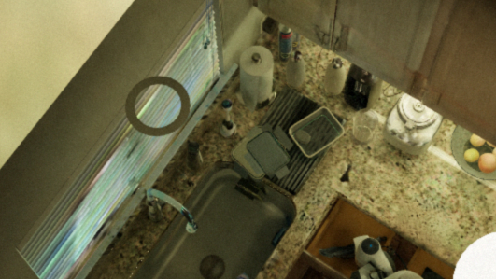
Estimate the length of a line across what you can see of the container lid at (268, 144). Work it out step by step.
Actual size ≈ 19.7 cm
Edges: (264, 172), (271, 127)
Size in pixels = √((271 − 264)² + (172 − 127)²) = 46 px
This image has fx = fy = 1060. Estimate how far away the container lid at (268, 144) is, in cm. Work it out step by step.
Depth = focal length × actual size / size in pixels = 1060 × 19.7 / 46 = 454.0 cm
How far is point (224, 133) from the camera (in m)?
4.538
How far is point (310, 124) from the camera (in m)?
4.558
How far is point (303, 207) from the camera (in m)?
4.410
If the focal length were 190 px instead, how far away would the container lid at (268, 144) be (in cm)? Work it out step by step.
Depth = focal length × actual size / size in pixels = 190 × 19.7 / 46 = 81.4 cm
